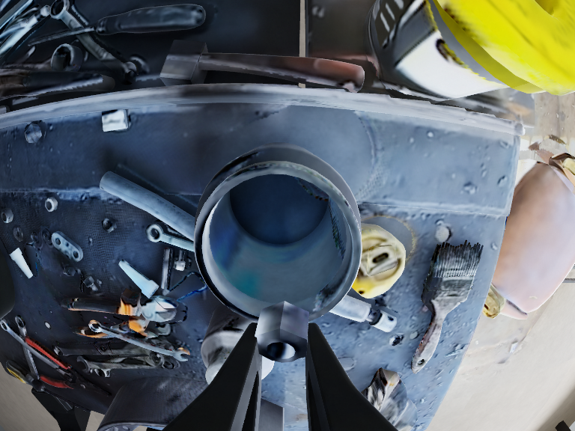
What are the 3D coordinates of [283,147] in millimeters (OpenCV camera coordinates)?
(-2, -31, 131)

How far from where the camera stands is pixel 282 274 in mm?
187

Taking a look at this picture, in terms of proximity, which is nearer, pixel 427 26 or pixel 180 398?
pixel 427 26

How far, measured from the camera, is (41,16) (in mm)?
172

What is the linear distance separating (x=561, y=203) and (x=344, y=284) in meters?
0.775

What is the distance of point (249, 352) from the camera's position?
69mm

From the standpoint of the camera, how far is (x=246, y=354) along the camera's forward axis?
0.068m

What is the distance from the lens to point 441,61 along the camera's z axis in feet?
0.388

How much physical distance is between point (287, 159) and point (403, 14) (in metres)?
0.098

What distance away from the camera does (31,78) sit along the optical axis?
169 millimetres

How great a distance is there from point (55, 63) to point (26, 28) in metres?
0.078

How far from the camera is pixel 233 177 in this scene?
0.111 metres

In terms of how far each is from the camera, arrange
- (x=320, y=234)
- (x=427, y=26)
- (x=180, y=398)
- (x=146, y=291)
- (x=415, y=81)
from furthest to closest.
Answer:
1. (x=180, y=398)
2. (x=146, y=291)
3. (x=320, y=234)
4. (x=415, y=81)
5. (x=427, y=26)

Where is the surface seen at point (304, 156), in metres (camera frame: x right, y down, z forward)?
(0.007, -0.026, 0.127)

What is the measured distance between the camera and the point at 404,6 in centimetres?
11.1

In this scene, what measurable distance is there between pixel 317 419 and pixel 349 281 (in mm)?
64

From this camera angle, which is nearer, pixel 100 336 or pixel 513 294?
pixel 100 336

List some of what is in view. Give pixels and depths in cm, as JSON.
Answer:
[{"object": "nut", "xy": [283, 322], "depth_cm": 7.7}, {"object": "link plate", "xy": [69, 244], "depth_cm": 24.2}, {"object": "paint brush", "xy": [443, 277], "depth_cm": 24.5}, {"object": "hammer", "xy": [189, 66], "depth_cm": 17.2}, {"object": "open jar", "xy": [278, 245], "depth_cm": 23.5}, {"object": "black screwdriver", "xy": [194, 17], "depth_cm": 18.0}]
